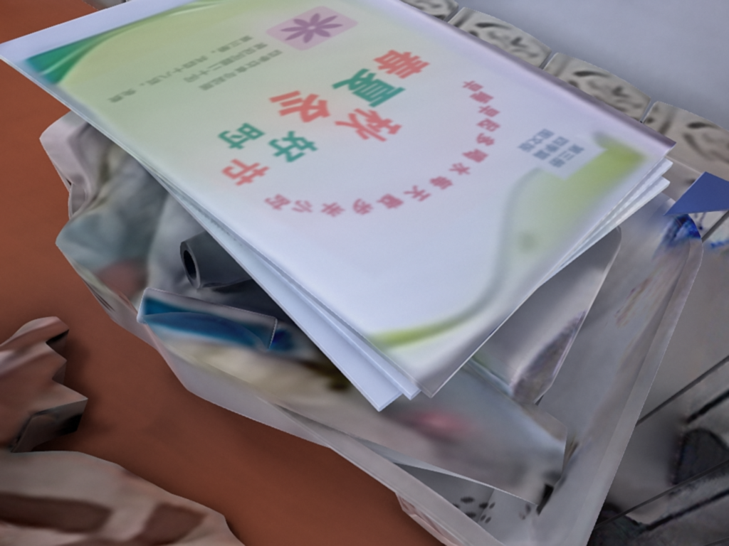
**Question:** Please report the distance between the lens and the spot at <673, 429>.
**Answer:** 24.1 inches from the camera.

**Question:** Please report the distance between the lens and the spot at <604, 97>.
**Answer:** 17.7 inches from the camera.

**Question:** Please report the distance between the lens and the spot at <1, 360>.
**Answer:** 13.2 inches from the camera.

**Question:** Please report the distance between the lens and the spot at <270, 228>.
**Answer:** 9.6 inches from the camera.

**Question:** Please report the distance between the lens and the spot at <255, 409>.
**Answer:** 12.0 inches from the camera.

